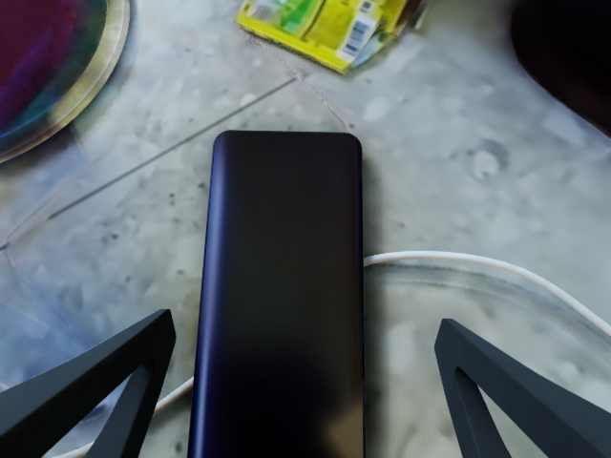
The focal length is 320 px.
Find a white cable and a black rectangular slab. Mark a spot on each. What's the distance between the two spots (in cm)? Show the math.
White cable: pixel (375, 260), depth ≈ 13.2 cm
Black rectangular slab: pixel (267, 278), depth ≈ 12.6 cm
Difference in the image plane ≈ 4.4 cm
Depth difference = 13.2 - 12.6 = 0.6 cm
Distance = √(difference in the image plane² + depth difference²) = √(4.4² + 0.6²) = 4.4 cm
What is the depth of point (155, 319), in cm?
9.5
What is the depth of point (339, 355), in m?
0.121
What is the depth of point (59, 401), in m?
0.060
